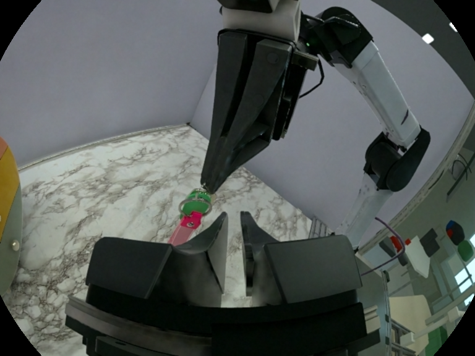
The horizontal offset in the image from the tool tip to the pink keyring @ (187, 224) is 5 centimetres to the left.
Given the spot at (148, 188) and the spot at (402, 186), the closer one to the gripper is the spot at (402, 186).
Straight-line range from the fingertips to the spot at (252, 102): 8 centimetres.
